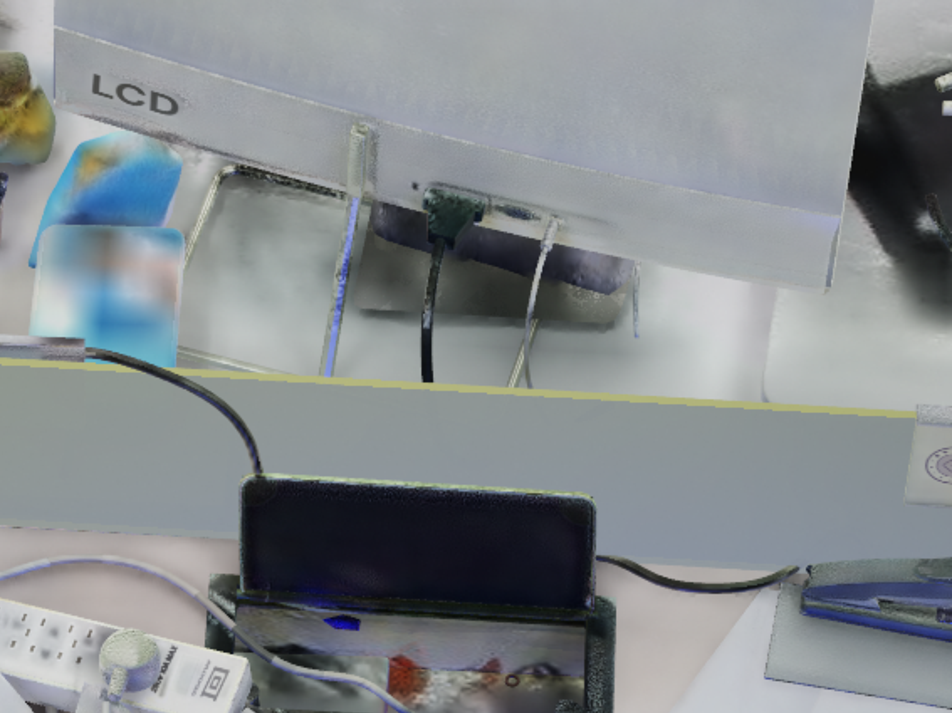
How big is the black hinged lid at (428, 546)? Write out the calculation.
Real size ≈ 23.2 cm
Edge pixels: (238, 535), (595, 557)
Apparent size = √((595 - 238)² + (557 - 535)²) = 358 px
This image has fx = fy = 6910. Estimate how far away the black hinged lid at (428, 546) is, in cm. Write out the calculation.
Depth = focal length · real size / apparent size = 6910 · 23.2 / 358 = 447.8 cm
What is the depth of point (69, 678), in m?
4.431
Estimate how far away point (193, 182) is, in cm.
473.5
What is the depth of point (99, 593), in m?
4.523
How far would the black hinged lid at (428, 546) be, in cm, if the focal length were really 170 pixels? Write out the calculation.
Depth = focal length · real size / apparent size = 170 · 23.2 / 358 = 11.0 cm
